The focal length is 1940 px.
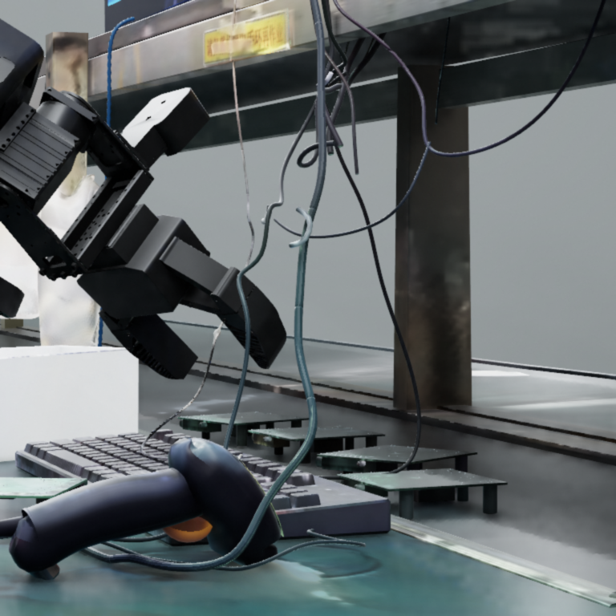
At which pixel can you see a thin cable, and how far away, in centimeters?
[217, 334], 153.8 centimeters

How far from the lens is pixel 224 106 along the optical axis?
2743mm

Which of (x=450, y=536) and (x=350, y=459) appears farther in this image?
(x=350, y=459)

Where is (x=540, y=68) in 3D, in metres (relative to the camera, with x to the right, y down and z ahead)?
(0.223, -0.230, 1.858)

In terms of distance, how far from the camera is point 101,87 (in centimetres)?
193.8

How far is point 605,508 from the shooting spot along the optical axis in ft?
4.494

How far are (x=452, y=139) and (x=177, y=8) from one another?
1.588 feet

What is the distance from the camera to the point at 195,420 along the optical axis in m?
1.830

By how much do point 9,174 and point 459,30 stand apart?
57.5cm

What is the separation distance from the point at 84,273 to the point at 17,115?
0.382 feet

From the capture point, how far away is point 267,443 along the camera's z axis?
66.76 inches

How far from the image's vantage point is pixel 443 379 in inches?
82.73

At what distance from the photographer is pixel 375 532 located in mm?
1203

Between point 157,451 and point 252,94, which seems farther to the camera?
point 252,94

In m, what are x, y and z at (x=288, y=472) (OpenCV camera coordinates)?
(-0.011, 0.089, 1.056)

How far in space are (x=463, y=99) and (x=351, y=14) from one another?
0.730 metres

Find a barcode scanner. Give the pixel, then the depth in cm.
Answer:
[218,477], 106.0 cm

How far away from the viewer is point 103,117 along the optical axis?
2974mm

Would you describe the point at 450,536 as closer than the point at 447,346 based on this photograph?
Yes
